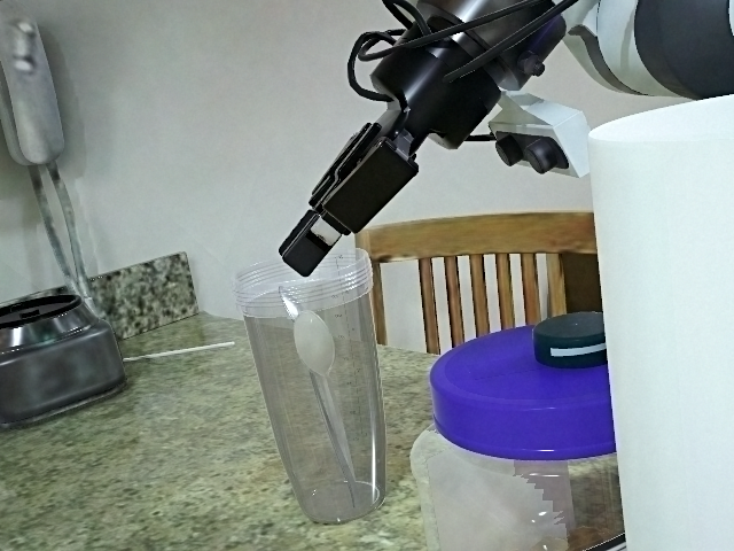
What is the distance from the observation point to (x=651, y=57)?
0.482 meters

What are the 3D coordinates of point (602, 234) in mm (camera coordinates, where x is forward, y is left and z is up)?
(236, -67, 12)

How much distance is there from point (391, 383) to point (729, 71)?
20.16 inches

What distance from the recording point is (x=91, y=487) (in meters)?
0.752

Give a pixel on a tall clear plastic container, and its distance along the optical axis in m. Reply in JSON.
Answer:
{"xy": [328, 342], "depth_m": 0.569}

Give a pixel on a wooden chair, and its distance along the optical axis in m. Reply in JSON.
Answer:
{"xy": [453, 235], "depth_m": 1.389}

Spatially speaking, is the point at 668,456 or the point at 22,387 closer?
the point at 668,456

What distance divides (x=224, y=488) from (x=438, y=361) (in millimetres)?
367

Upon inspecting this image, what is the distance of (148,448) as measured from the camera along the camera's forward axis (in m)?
0.820

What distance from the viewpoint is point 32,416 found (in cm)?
94.1

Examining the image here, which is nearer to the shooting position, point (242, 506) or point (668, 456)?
point (668, 456)

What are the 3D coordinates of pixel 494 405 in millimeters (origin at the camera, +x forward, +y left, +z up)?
(338, -52, -53)

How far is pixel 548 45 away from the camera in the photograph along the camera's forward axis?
1.713 ft

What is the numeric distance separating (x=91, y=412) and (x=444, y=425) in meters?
0.687

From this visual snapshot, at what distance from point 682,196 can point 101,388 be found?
89.2cm

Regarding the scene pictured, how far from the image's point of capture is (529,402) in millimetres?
335

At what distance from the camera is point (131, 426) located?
0.887 meters

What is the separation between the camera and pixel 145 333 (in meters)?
1.272

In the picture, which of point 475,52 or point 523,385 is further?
point 475,52
